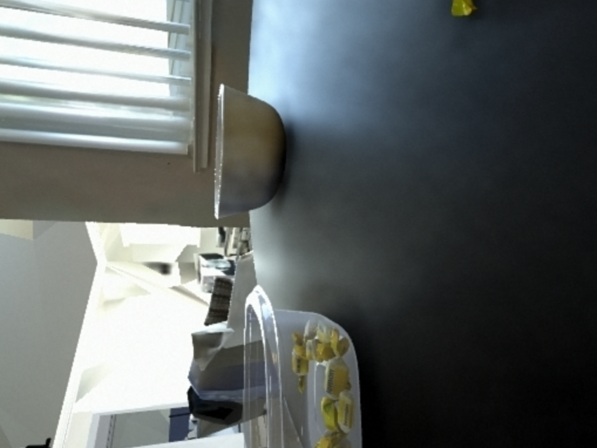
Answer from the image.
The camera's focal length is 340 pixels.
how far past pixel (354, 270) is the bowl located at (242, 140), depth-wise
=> The bowl located at (242, 140) sits 137 millimetres further back.
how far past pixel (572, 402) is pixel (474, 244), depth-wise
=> Pixel (474, 244) sits 38 millimetres further back.
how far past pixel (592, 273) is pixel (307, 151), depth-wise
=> Pixel (307, 151) sits 247 millimetres further back.
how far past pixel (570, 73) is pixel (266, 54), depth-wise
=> Pixel (266, 54) sits 475 millimetres further back.
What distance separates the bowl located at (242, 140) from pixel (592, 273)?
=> approx 321 millimetres
